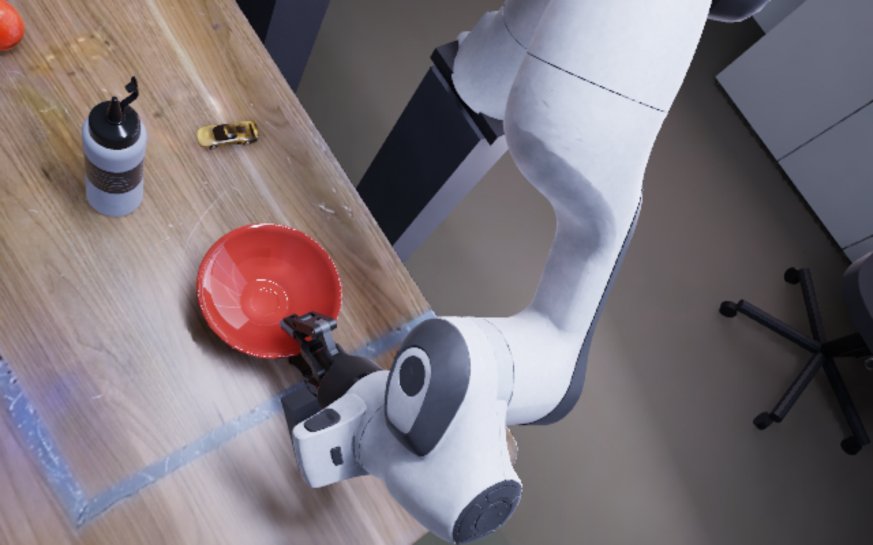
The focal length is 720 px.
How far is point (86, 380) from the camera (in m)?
0.760
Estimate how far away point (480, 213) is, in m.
2.131
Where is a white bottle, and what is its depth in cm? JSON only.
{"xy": [112, 172], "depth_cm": 73.8}
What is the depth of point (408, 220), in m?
1.352
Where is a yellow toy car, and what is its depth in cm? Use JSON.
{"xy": [244, 138], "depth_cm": 92.3}
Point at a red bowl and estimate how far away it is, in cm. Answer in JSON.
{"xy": [242, 297], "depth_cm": 85.2}
